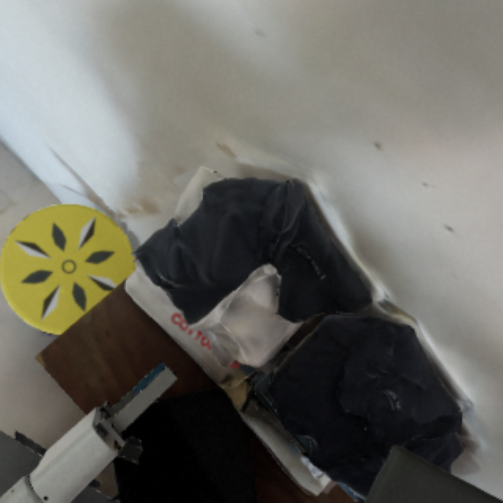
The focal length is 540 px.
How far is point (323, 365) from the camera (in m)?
0.708
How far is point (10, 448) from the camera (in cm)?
150.3
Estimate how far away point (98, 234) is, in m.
1.433
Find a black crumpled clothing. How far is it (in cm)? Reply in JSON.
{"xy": [337, 378], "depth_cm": 72.1}
